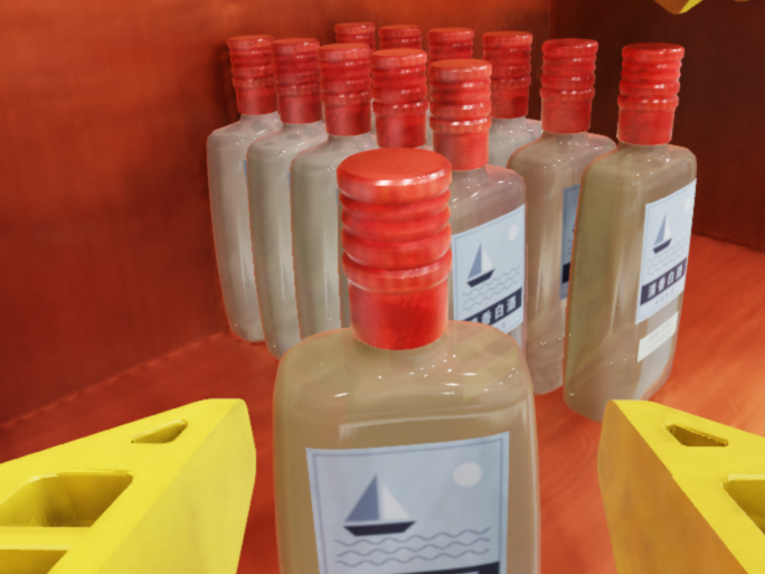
Lining the jaws up with point (343, 467) requires a translation of 1.6 cm left and 4.1 cm down.
In the wrist camera view, aligning the jaws with point (582, 520) takes a move of 6.0 cm right and 14.6 cm down.
Along the gripper's pointing direction, point (641, 5) lies ahead of the fingertips by 41.9 cm.
In the pointing direction, the distance still to close between the jaws and point (343, 467) is 2.8 cm.
